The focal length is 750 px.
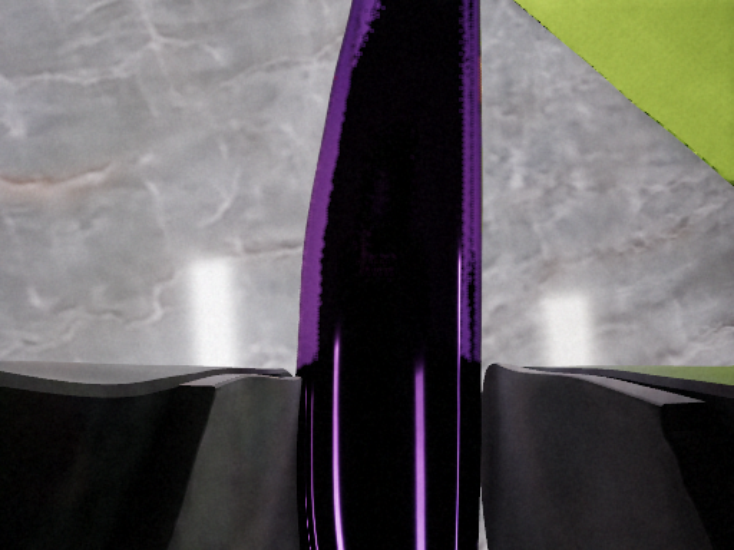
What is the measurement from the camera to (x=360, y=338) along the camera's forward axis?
0.078 metres

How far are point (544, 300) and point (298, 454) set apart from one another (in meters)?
0.137

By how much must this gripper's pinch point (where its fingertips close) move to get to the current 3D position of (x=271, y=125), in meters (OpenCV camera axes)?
(-0.028, -0.049, 0.123)

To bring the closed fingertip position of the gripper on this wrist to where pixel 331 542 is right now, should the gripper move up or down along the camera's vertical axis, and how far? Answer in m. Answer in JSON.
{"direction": "down", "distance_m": 0.019}

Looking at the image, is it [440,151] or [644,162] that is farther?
[644,162]

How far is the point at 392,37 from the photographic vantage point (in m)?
0.081

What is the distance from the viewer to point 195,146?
20.5 centimetres

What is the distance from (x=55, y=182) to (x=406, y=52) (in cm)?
15.3

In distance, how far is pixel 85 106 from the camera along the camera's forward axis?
205 millimetres

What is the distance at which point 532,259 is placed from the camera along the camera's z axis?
20.4cm

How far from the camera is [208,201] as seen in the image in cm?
20.5

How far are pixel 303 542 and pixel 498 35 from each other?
163 millimetres

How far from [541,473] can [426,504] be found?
0.020 m

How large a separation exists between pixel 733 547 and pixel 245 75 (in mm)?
194

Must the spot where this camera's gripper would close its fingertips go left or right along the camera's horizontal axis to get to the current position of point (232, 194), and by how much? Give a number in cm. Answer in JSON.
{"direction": "left", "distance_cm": 3.9}

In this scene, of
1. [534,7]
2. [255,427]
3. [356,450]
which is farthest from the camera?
[534,7]

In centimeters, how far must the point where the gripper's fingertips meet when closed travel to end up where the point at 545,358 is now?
13.1

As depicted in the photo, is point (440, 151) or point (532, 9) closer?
point (440, 151)

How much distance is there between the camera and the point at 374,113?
8.0 centimetres

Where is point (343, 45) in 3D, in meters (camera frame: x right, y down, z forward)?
(-0.003, -0.025, 0.082)

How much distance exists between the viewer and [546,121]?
20.4 cm

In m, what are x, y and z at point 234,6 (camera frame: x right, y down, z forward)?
(-0.036, -0.073, 0.205)

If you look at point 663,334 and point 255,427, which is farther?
point 663,334

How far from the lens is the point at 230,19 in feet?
0.674

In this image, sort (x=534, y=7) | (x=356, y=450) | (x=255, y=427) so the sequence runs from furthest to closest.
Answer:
(x=534, y=7)
(x=356, y=450)
(x=255, y=427)

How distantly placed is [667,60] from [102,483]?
209 millimetres

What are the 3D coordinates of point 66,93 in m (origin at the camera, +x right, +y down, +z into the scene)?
(-0.082, -0.049, 0.205)
